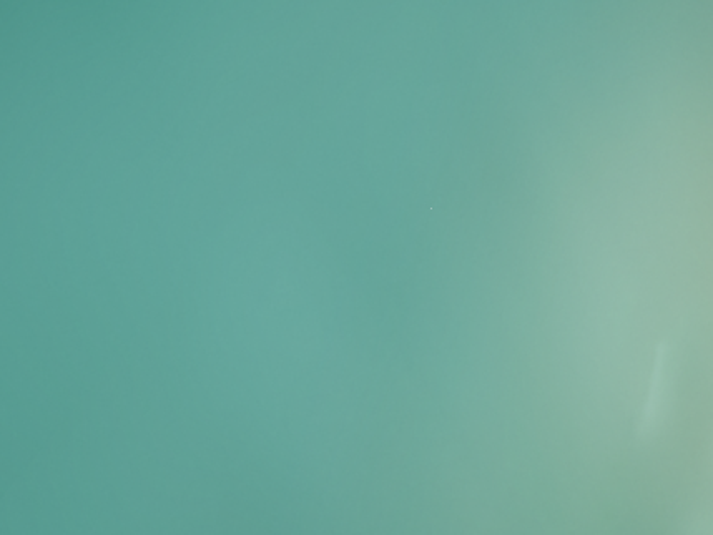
Input: Range to point (376, 251) in m? No need to be exact.
Output: The camera is 1.7 meters from point (376, 251).
Input: So how far away from us is point (358, 32) in this picture in m? No need to be exact.
Output: I'd estimate 1.8 meters.
Input: How far away does point (509, 142) sit from the point where this was shot in m? No need to be exact.
Output: Approximately 1.8 meters.
Input: how about point (122, 402), is it farther than 3.5 meters from the camera
Output: nope
Input: Would you say point (223, 507) lies more than 1 meter from where the camera is?
Output: yep
Input: how far away is point (230, 353) from the camera in this shot
Use m. No need to be exact.
Output: 1.7 meters or so.
